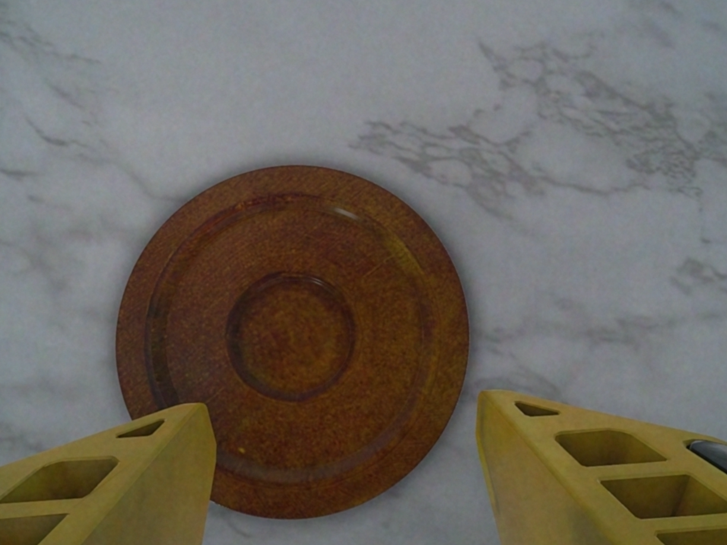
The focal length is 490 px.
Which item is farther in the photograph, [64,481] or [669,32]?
[669,32]

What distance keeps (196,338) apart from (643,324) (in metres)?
0.146

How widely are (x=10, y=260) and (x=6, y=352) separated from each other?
0.099ft

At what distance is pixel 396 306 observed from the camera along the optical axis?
0.156 metres

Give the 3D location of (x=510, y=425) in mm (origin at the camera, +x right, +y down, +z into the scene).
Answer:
(23, 24, 76)

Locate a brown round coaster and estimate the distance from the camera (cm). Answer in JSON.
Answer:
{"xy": [289, 313], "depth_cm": 15.7}

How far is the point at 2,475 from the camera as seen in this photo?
66mm

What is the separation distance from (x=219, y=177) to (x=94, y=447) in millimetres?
111

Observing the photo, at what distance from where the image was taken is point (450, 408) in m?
0.151

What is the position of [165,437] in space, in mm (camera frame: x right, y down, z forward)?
(-30, 25, 75)

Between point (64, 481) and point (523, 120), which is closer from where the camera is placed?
point (64, 481)

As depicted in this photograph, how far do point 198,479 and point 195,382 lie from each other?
0.071 m

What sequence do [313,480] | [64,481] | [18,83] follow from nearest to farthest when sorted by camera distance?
[64,481]
[313,480]
[18,83]

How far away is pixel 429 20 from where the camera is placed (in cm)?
17.3

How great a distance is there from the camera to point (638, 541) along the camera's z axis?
1.86 inches

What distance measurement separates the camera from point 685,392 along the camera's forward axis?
0.532 feet

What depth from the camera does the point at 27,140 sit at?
0.552ft

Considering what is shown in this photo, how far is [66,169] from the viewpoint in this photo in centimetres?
16.7
